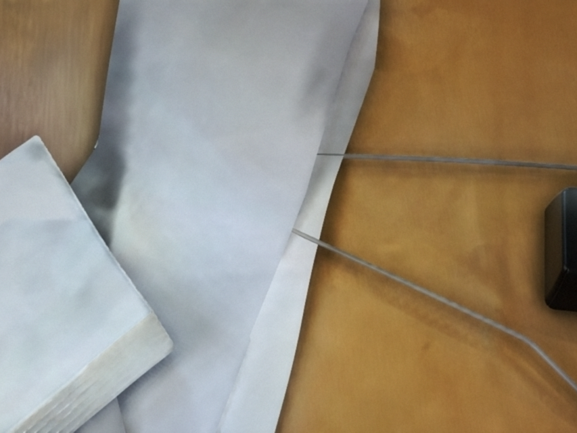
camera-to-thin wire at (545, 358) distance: 48.8 centimeters
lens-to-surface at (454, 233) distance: 53.0 centimeters
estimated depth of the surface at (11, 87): 56.5 centimeters
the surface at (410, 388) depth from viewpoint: 49.2 centimeters
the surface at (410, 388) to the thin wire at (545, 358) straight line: 5.8 centimeters
